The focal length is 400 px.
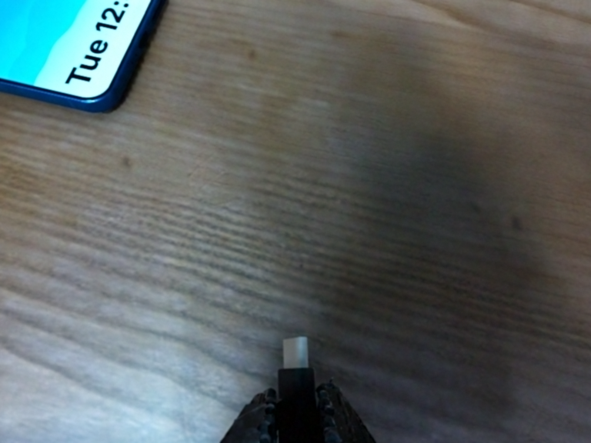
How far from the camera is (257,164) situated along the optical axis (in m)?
0.153

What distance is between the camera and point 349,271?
13.9cm

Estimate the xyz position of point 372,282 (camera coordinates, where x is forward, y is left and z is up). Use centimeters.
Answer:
(13.8, -2.7, -2.1)

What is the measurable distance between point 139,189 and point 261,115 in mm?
55

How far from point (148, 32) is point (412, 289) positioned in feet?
0.493

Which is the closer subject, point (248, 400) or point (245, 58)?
point (248, 400)

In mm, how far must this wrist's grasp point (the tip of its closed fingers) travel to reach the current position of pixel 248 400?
39

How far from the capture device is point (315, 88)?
0.538ft

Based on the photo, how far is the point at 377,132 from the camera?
157mm

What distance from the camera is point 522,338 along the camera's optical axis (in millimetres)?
132

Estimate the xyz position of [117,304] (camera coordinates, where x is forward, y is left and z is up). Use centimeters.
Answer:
(13.6, 6.1, -2.8)

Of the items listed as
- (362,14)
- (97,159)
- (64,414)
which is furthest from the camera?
(362,14)

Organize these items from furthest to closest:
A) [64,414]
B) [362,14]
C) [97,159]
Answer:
[362,14] → [97,159] → [64,414]

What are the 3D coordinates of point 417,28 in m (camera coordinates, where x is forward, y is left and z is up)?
(0.174, -0.053, 0.085)

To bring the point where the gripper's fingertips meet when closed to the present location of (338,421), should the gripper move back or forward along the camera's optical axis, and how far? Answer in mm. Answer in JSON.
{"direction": "back", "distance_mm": 21}

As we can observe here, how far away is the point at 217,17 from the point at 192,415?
0.527ft

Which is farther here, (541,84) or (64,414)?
(541,84)

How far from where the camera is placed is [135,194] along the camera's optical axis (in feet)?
0.490

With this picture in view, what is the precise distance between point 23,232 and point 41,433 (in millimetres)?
69

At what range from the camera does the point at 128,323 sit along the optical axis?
0.134 meters

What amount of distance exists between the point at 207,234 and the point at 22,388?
7.6 cm

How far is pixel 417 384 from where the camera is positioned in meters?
0.127

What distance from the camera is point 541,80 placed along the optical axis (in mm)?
164

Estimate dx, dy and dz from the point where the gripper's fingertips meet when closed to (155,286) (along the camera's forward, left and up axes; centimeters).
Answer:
(4.6, 4.9, 2.2)

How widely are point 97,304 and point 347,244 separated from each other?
3.52 inches

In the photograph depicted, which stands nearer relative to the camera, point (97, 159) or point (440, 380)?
point (440, 380)

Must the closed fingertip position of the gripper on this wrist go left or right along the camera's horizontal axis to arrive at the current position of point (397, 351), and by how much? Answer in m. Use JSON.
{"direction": "right", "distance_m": 0.033}
